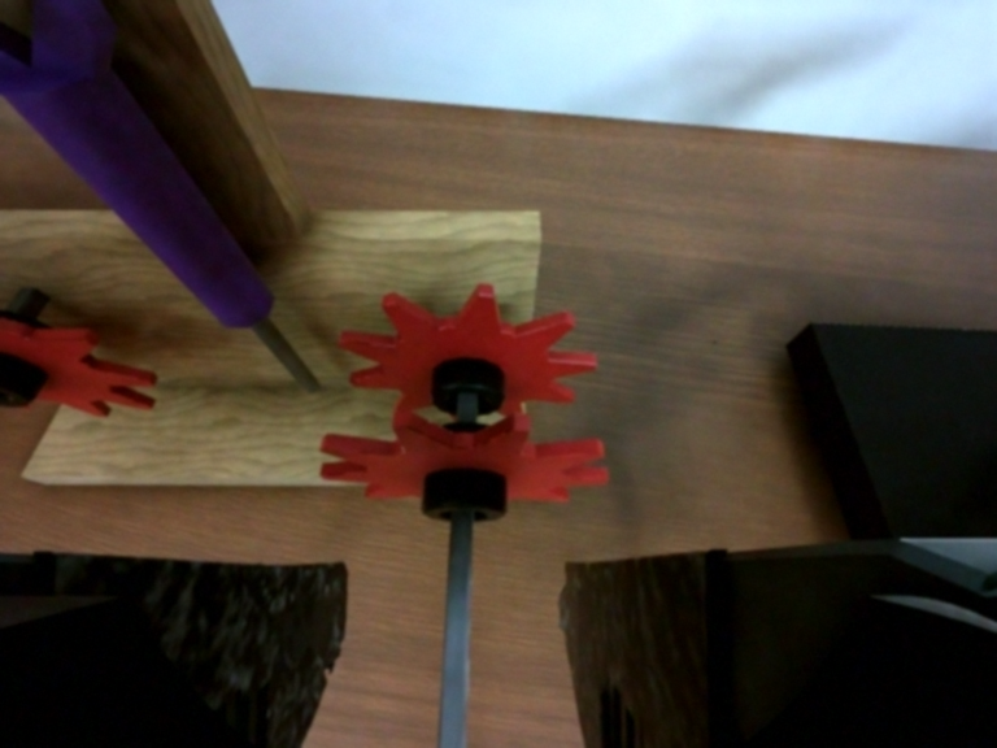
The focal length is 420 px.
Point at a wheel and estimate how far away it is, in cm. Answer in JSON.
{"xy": [445, 453], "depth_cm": 10.2}
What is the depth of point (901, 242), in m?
0.268
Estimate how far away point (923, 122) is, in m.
0.308
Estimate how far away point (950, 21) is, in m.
0.259
